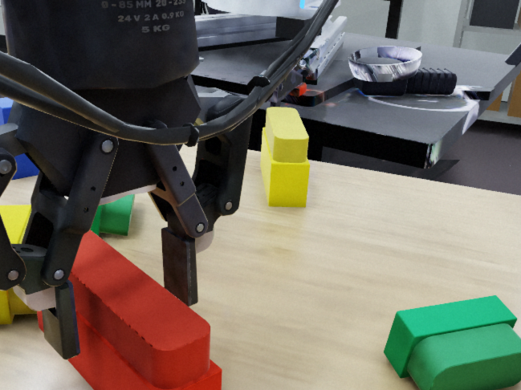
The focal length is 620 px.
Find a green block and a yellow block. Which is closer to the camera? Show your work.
Green block: pixel (457, 367), depth ≈ 29.9 cm
Yellow block: pixel (290, 135), depth ≈ 49.7 cm
Comparison: 29.9 < 49.7
Answer: green block
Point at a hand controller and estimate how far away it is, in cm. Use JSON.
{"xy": [404, 71], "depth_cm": 75.1}
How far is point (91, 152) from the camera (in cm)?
24.3
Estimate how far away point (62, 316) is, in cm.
26.8
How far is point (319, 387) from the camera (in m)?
0.32
